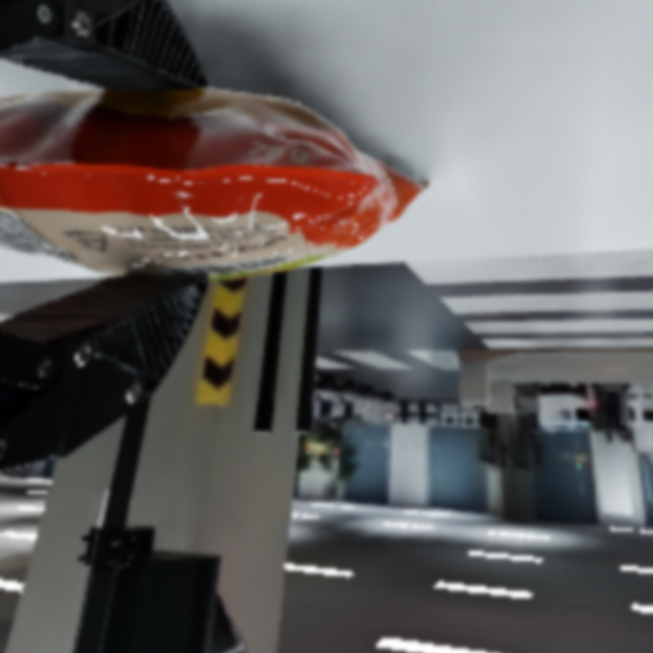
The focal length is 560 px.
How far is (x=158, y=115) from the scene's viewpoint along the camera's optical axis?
14.9cm

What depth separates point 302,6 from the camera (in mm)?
169

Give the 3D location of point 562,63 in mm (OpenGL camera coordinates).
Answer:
(92, 104, -184)

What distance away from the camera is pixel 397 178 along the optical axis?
10.36 inches

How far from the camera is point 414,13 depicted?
166mm

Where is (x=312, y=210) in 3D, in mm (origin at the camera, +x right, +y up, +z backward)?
(-2, 31, -132)

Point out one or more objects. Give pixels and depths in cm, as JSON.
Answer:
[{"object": "orange snack bag", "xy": [41, 195], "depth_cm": 14.3}]

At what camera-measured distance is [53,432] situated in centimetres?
13.2

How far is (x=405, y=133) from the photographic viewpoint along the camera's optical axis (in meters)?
0.251

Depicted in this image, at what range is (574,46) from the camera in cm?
17.4

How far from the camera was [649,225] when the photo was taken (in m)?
0.344
